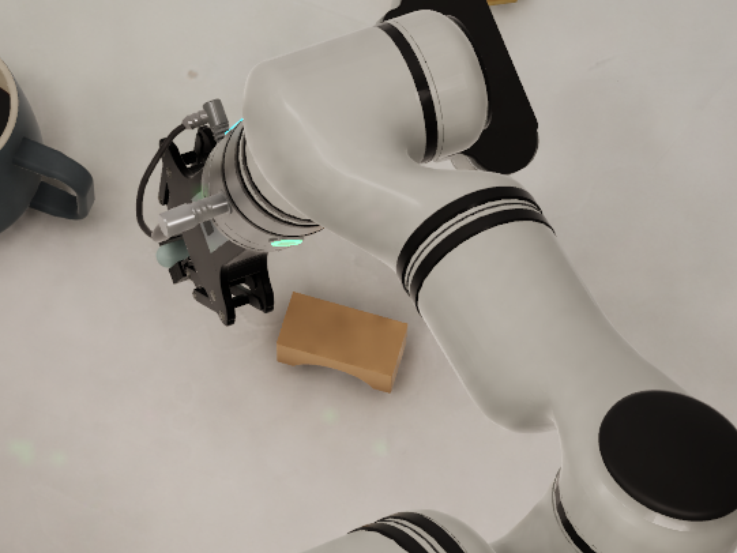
I'd like the distance from the camera to the light brown block seen at <335, 348>. Round it. Answer in a sentence.
Answer:
Its depth is about 175 centimetres.
Could you estimate how far the spot at pixel <736, 66> is from the camera? Round it. Answer in a sentence.
Answer:
The camera is 184 centimetres from the spot at pixel <736, 66>.
Relative to the spot at pixel <474, 83>, how far back does the spot at pixel <222, 405> sit? Round it. Answer in a sentence.
Answer:
It's 41 centimetres deeper.
Please report the distance between the lens and the spot at pixel <305, 127>. Round it. Answer in a sentence.
Answer:
It's about 133 centimetres away.
